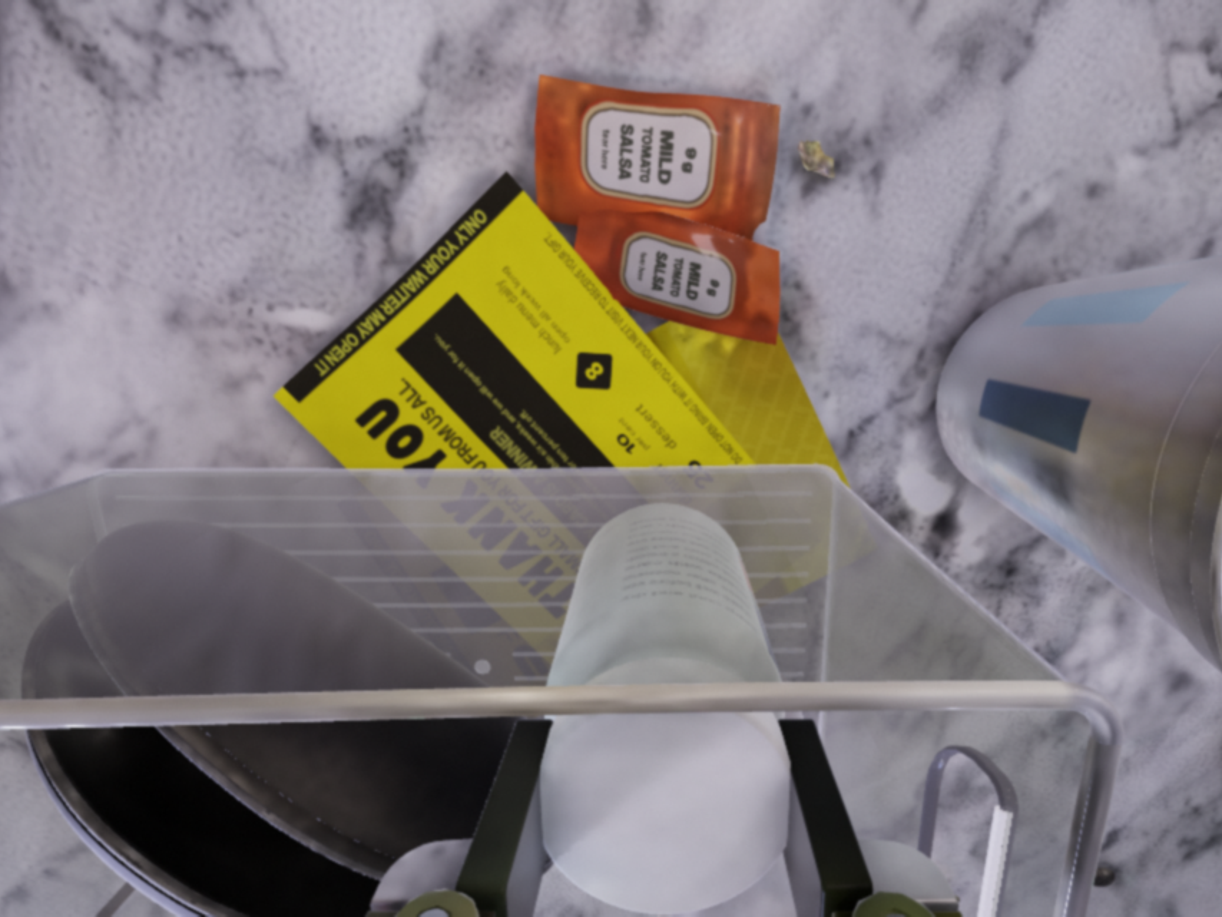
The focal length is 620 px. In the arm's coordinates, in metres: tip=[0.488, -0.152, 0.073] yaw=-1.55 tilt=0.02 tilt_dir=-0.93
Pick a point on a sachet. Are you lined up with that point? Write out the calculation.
Sachet: at (682, 272)
Going straight down, the gripper lands at: (662, 584)
Offset right in the image ≈ 0.006 m
Offset up in the image ≈ 0.097 m
Image right, in the arm's axes = (cos(yaw), sin(yaw)) = (cos(-1.55), sin(-1.55)) = (0.021, -1.000)
Image up, in the arm's axes = (-sin(yaw), cos(yaw)) = (1.000, 0.021)
Move = offset right × image right + offset up × image up = 0.006 × (0.021, -1.000) + 0.097 × (1.000, 0.021) = (0.097, -0.004) m
New position = tip + move = (0.488, -0.152) + (0.097, -0.004) = (0.585, -0.156) m
Distance to move = √(0.097² + (-0.004)²) = 0.097 m
Lined up (within 0.02 m)? 0.097 ≥ 0.02, so no
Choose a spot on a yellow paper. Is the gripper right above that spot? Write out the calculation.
Yellow paper: at (772, 397)
Going straight down, the gripper lands at: (662, 584)
Offset right in the image ≈ 0.035 m
Offset up in the image ≈ 0.058 m
Image right, in the arm's axes = (cos(yaw), sin(yaw)) = (cos(-1.55), sin(-1.55)) = (0.021, -1.000)
Image up, in the arm's axes = (-sin(yaw), cos(yaw)) = (1.000, 0.021)
Move = offset right × image right + offset up × image up = 0.035 × (0.021, -1.000) + 0.058 × (1.000, 0.021) = (0.059, -0.034) m
New position = tip + move = (0.488, -0.152) + (0.059, -0.034) = (0.547, -0.186) m
Distance to move = √(0.059² + (-0.034)²) = 0.068 m
Lined up (within 0.02 m)? 0.068 ≥ 0.02, so no
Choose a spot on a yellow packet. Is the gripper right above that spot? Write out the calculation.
Yellow packet: at (493, 348)
Going straight down, the gripper lands at: (662, 584)
Offset right in the image ≈ -0.053 m
Offset up in the image ≈ 0.074 m
Image right, in the arm's axes = (cos(yaw), sin(yaw)) = (cos(-1.55), sin(-1.55)) = (0.021, -1.000)
Image up, in the arm's axes = (-sin(yaw), cos(yaw)) = (1.000, 0.021)
Move = offset right × image right + offset up × image up = -0.053 × (0.021, -1.000) + 0.074 × (1.000, 0.021) = (0.073, 0.055) m
New position = tip + move = (0.488, -0.152) + (0.073, 0.055) = (0.561, -0.097) m
Distance to move = √(0.073² + 0.055²) = 0.091 m
Lined up (within 0.02 m)? 0.091 ≥ 0.02, so no
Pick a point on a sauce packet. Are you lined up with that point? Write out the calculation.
Sauce packet: at (661, 161)
Going straight down, the gripper lands at: (662, 584)
Offset right in the image ≈ 0.000 m
Offset up in the image ≈ 0.128 m
Image right, in the arm's axes = (cos(yaw), sin(yaw)) = (cos(-1.55), sin(-1.55)) = (0.021, -1.000)
Image up, in the arm's axes = (-sin(yaw), cos(yaw)) = (1.000, 0.021)
Move = offset right × image right + offset up × image up = 0.000 × (0.021, -1.000) + 0.128 × (1.000, 0.021) = (0.128, 0.003) m
New position = tip + move = (0.488, -0.152) + (0.128, 0.003) = (0.616, -0.149) m
Distance to move = √(0.128² + 0.003²) = 0.128 m
Lined up (within 0.02 m)? 0.128 ≥ 0.02, so no
